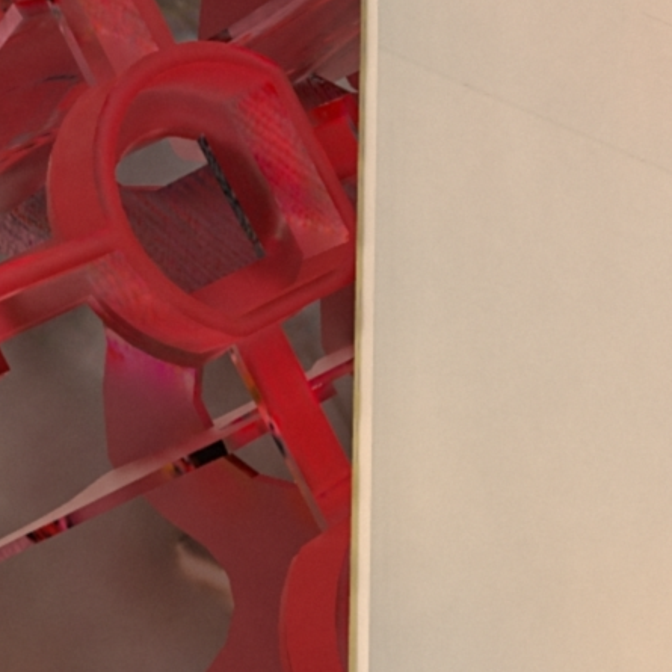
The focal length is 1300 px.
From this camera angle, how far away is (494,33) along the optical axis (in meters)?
0.193

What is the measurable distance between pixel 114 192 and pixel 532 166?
63 mm

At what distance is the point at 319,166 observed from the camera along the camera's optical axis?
18.3 cm

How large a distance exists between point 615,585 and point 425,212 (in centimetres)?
5.8

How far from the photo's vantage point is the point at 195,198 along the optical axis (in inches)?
9.50

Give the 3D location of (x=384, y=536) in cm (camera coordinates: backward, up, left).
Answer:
(-15.8, -2.4, -0.6)

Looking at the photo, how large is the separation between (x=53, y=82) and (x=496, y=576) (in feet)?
0.344

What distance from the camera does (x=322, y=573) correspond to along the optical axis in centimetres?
17.1

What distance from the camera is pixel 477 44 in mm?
190

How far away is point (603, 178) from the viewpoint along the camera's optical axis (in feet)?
0.659

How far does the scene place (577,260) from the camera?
0.192 meters

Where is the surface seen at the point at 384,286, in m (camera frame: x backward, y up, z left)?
(-0.167, 0.006, -0.006)

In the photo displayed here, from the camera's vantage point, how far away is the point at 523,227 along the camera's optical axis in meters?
0.187

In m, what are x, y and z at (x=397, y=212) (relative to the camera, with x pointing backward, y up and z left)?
(-0.172, 0.016, -0.008)

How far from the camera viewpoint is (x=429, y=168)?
6.99 inches

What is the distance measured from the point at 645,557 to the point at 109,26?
10.6 cm
